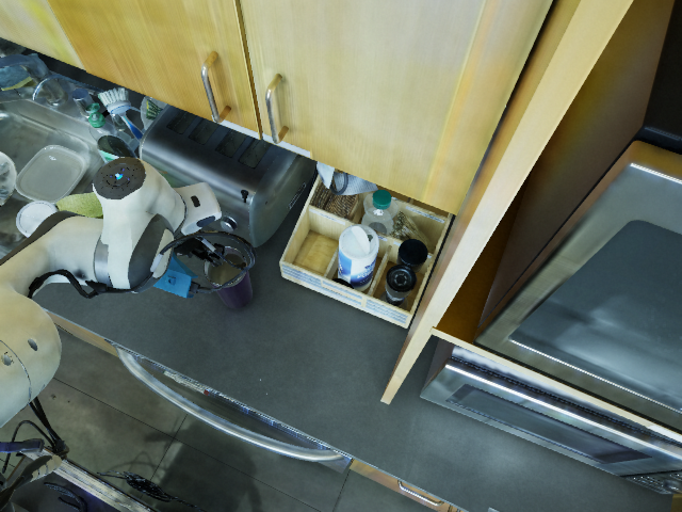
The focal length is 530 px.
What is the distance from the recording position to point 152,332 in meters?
1.133

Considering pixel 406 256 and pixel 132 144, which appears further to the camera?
pixel 132 144

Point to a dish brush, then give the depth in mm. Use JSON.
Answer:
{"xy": [123, 104], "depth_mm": 1100}

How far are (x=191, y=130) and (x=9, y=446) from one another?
0.716 m

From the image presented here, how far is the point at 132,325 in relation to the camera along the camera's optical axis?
1.138 meters

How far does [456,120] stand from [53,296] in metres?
0.983

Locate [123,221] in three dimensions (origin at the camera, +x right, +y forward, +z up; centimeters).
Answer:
(-28.6, 69.9, 4.6)

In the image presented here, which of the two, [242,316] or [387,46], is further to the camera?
[242,316]

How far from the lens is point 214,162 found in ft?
3.510

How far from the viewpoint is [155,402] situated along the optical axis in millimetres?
1903

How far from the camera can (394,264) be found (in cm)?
120.2

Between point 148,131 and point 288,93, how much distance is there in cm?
55.3

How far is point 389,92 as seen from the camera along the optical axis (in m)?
0.583

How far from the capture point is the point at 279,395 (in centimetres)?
108.4

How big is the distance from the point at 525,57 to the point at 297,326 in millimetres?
792

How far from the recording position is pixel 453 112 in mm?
568

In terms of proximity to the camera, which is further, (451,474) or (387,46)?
(451,474)

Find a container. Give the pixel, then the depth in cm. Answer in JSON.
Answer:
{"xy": [418, 252], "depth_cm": 105.1}

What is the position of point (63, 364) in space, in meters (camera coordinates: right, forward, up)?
(-1.019, 1.953, -0.397)
